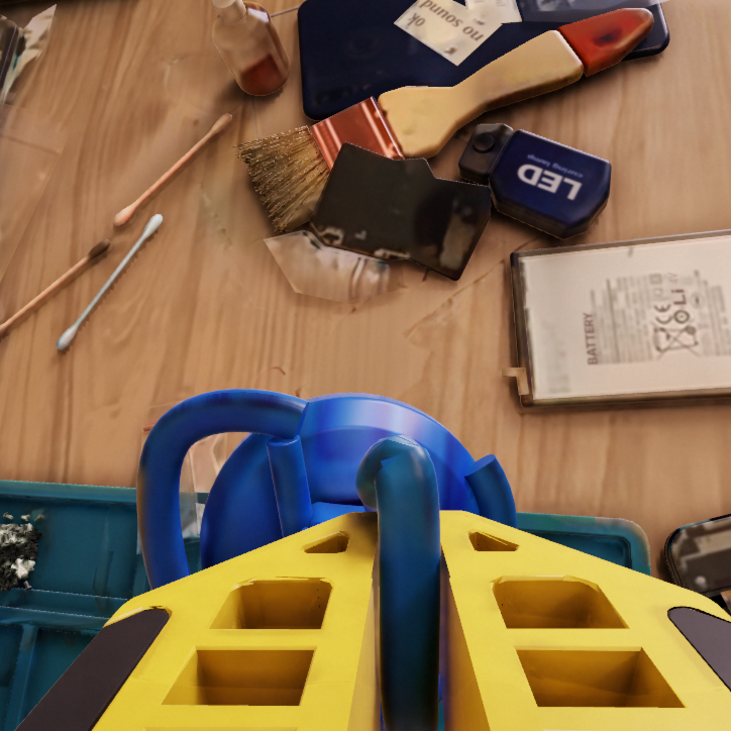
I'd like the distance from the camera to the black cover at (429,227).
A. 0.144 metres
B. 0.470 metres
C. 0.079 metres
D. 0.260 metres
D.
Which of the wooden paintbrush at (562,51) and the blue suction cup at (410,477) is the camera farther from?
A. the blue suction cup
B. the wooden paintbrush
B.
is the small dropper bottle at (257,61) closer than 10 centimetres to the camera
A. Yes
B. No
B.
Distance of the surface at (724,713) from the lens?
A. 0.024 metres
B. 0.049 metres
B.
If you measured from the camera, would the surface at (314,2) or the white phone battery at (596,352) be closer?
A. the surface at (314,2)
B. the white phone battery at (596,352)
B.
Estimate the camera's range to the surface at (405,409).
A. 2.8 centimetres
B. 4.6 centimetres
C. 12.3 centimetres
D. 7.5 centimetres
C.
